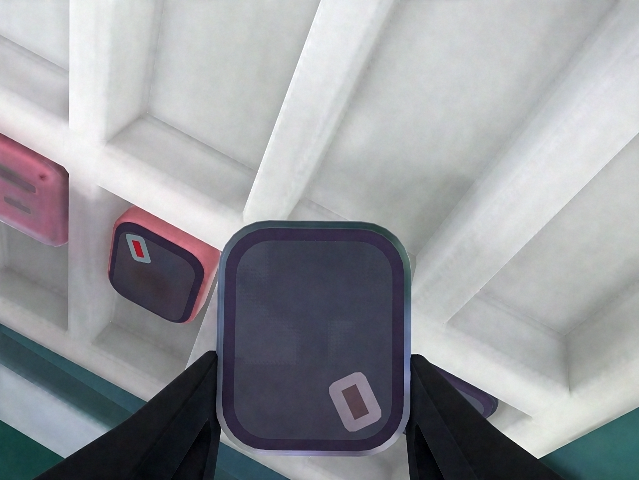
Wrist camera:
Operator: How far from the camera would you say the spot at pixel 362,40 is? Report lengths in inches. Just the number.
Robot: 4.5
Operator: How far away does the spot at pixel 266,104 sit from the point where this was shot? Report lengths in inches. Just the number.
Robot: 6.3
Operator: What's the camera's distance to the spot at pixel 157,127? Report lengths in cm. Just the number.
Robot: 17.5
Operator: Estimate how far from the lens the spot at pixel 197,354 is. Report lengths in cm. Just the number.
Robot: 22.1
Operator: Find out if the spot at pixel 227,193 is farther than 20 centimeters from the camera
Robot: no
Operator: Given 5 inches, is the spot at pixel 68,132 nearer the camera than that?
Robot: no
